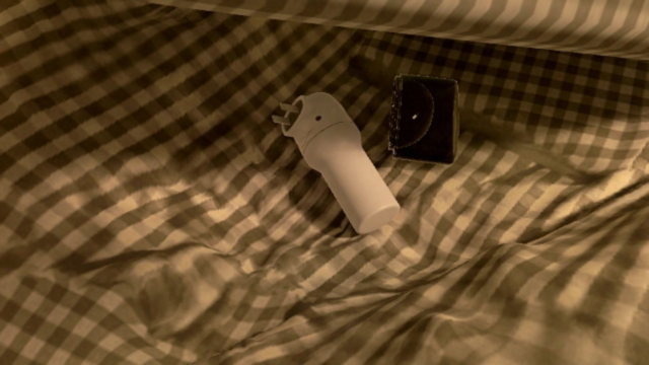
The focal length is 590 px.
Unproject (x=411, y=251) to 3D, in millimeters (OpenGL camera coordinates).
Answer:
(61, -49, -417)

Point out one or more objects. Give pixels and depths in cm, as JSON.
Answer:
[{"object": "glossy black case", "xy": [427, 134], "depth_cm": 42.2}]

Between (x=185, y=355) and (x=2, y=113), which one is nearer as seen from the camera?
(x=185, y=355)

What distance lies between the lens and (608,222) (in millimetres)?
344

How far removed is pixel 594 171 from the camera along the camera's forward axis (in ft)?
1.398

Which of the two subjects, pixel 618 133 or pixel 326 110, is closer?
pixel 326 110

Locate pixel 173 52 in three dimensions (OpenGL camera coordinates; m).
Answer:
(-0.110, 0.095, -0.429)

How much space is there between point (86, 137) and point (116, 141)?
0.059 ft

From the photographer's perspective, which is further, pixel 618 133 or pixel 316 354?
pixel 618 133

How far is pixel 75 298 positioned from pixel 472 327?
20.9 cm

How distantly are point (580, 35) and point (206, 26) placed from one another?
27.0 centimetres

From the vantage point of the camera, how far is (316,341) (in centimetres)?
31.4

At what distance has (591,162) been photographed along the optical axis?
43.0 cm

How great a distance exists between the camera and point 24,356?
0.295 metres

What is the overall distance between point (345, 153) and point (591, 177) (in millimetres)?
181

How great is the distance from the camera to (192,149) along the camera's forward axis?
410 millimetres

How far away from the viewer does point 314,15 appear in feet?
0.834

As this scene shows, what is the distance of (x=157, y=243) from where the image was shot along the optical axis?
1.181ft
